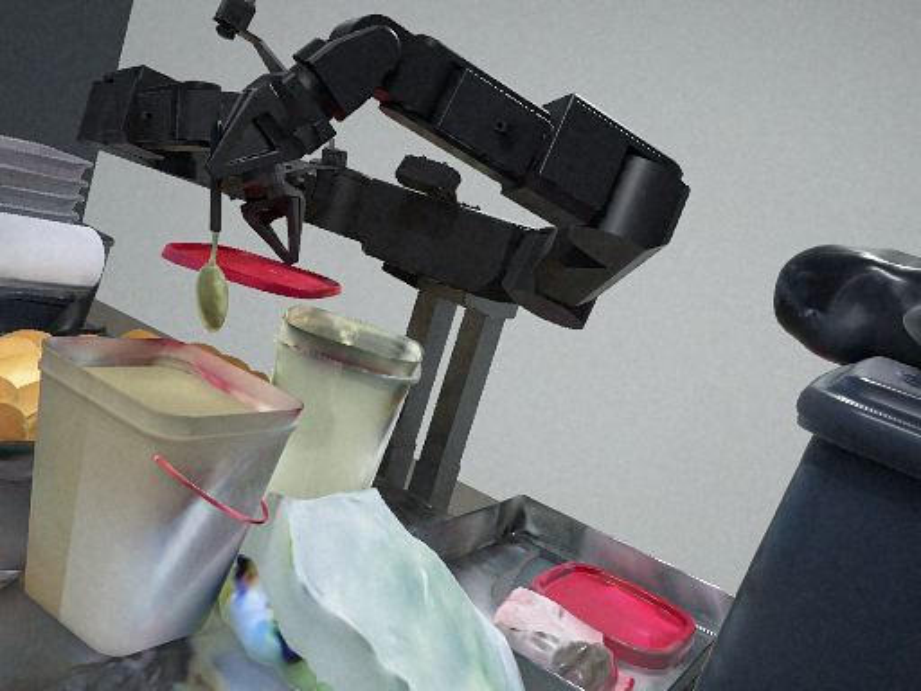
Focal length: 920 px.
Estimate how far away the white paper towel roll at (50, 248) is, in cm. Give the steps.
Actual size ≈ 10.1 cm
Edge pixels: (48, 289), (53, 221)
Size in pixels = √((53 − 48)² + (289 − 221)²) = 68 px
Distance from the camera = focal length × actual size / size in pixels = 920 × 10.1 / 68 = 136.6 cm
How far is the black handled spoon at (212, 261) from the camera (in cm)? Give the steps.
Actual size ≈ 13.9 cm
Edge pixels: (212, 176), (212, 332)
Size in pixels = 332 − 176 = 156 px
Distance from the camera = focal length × actual size / size in pixels = 920 × 13.9 / 156 = 82.0 cm
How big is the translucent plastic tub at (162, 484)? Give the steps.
Actual size ≈ 26.5 cm
Edge pixels: (154, 645), (173, 340)
Size in pixels = √((173 − 154)² + (645 − 340)²) = 306 px
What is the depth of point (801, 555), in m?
0.527
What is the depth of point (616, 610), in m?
1.044
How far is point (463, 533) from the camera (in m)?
1.095
